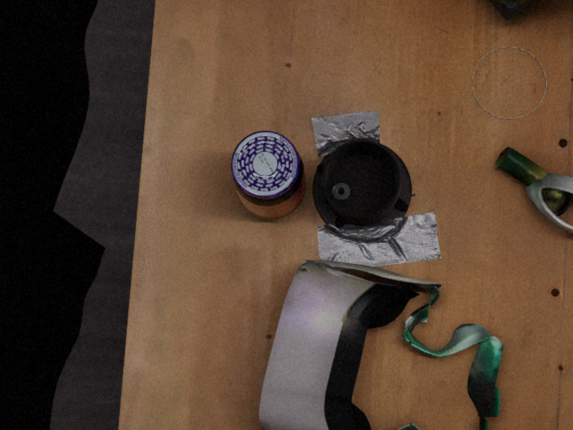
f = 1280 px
(1) Along the viewing direction, how far away is pixel (294, 262)?
Solution: Around 1.35 m
(2) Camera distance of the white vr headset @ (290, 386)?
Solution: Around 1.25 m
(3) So is the black jar holder @ (376, 169) further from the camera than 0.7 m, would you say? True or false?
Solution: True
(4) Next: pixel (330, 388) or pixel (20, 277), which is closer to the camera?
Solution: Pixel (330, 388)
